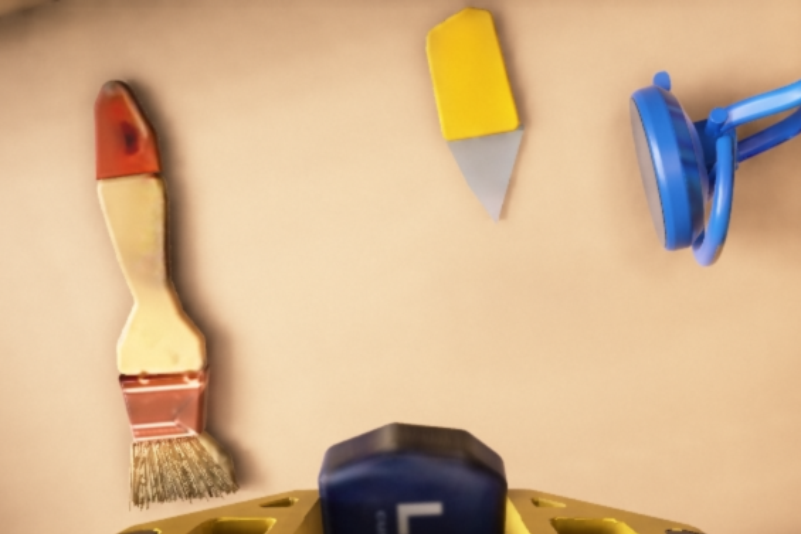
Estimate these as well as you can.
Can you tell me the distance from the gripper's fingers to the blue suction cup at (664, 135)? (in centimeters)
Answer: ~15.6 cm
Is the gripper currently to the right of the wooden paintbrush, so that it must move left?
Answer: yes
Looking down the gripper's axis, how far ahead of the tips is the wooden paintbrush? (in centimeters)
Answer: ~16.0 cm
